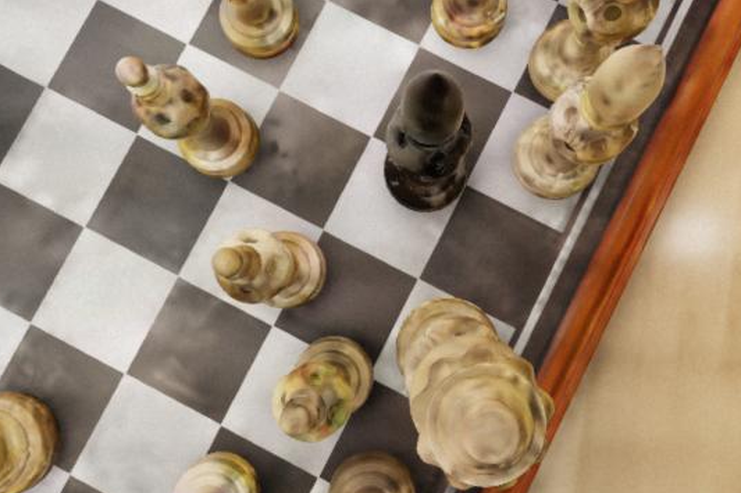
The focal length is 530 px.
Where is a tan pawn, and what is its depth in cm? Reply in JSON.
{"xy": [239, 257], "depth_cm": 13.1}
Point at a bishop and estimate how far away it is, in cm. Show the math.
Pixel: (598, 136)
Edge pixels: (565, 89), (624, 147)
Span in pixels = √((624 − 565)² + (147 − 89)²) = 83 px
Physical span ≈ 2.3 cm
Depth = focal length × physical span / span in pixels = 530 × 2.3 / 83 = 14.7 cm
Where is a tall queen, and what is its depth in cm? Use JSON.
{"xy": [470, 439], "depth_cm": 8.6}
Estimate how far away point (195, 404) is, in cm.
19.1
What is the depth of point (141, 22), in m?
0.20
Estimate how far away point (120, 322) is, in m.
0.19
